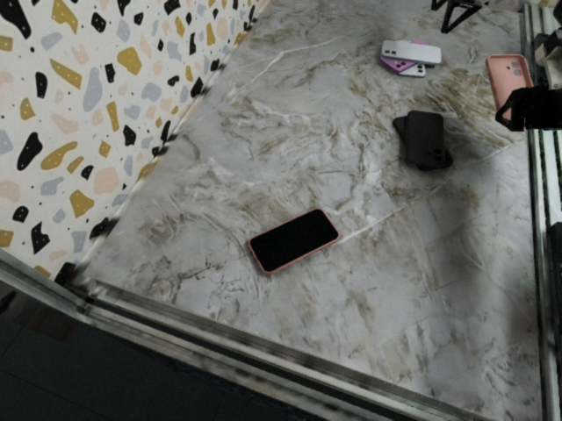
Under 980 millimetres from the camera, the phone at column 307, row 240? Return a boolean.
Answer: true
how far apart pixel column 263, row 32 and the phone at column 307, row 240
Tell me briefly.
Answer: Estimated: 667 millimetres.
how far away is pixel column 356, row 86 from the camera in this shot
Answer in a sentence.
Answer: That's 824 millimetres.
How much distance separates the camera from pixel column 263, row 32? Answer in a sentence.
Answer: I'd say 954 millimetres.
Give me the range from the camera to pixel column 390, row 388. Answer in a sentence.
Answer: I'd estimate 492 millimetres.
